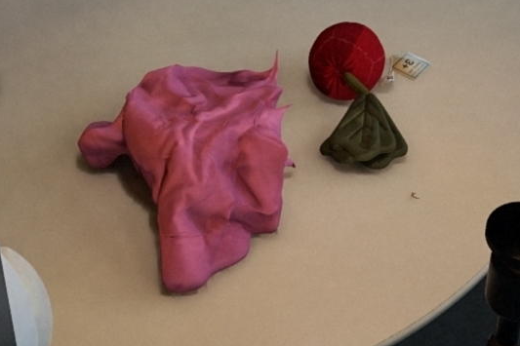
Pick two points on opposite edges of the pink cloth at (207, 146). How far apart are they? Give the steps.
Physical size ≈ 19.0 cm
Opposite edges: (159, 69), (261, 233)
Apparent size = sqrt((261 - 159)^2 + (233 - 69)^2) = 193 px
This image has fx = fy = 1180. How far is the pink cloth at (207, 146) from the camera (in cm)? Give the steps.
Depth = focal length * physical size / apparent size = 1180 * 19.0 / 193 = 116.2 cm
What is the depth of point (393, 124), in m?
1.16
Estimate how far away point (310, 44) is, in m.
1.30
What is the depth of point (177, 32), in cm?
132.7
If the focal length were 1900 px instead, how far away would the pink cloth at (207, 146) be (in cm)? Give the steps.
Depth = focal length * physical size / apparent size = 1900 * 19.0 / 193 = 187.0 cm
